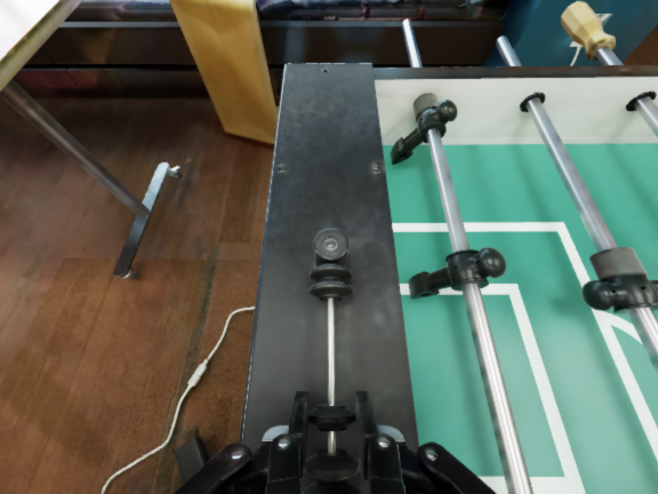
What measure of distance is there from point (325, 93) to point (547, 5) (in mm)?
1381

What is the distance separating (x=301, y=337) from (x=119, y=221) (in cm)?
143.5

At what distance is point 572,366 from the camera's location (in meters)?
0.299

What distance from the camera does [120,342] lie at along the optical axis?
3.313 feet

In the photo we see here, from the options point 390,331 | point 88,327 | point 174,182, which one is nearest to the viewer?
point 390,331

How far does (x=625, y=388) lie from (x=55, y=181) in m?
2.073

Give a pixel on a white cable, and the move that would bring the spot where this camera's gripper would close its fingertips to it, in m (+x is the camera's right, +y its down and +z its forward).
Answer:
(193, 380), offset (-0.473, 0.368, 0.774)

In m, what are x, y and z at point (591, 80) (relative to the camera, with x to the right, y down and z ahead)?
(0.339, -0.215, 0.354)

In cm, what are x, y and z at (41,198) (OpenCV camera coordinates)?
(-141.3, -23.8, 131.3)

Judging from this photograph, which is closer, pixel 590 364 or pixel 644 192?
pixel 590 364

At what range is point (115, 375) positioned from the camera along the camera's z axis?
0.959 meters

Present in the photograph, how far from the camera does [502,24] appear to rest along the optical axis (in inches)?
50.32

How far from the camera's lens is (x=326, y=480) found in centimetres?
14.3

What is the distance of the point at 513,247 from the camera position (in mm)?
363

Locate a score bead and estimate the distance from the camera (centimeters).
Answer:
(317, 416), 15.2 centimeters

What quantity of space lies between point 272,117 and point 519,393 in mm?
1367

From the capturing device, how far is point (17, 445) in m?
0.867

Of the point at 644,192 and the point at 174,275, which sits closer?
the point at 644,192

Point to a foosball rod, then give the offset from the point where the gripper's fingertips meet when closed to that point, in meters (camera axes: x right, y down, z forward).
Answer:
[459,271], offset (0.121, -0.071, 0.095)

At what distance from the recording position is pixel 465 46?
4.416ft
